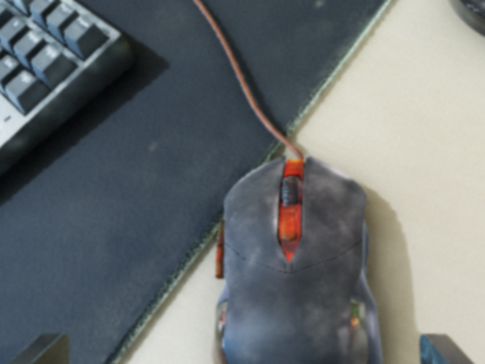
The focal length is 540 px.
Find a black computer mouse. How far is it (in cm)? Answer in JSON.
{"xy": [264, 356], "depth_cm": 19.2}
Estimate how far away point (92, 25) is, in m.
0.298
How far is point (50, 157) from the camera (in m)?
0.300
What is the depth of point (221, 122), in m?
0.294
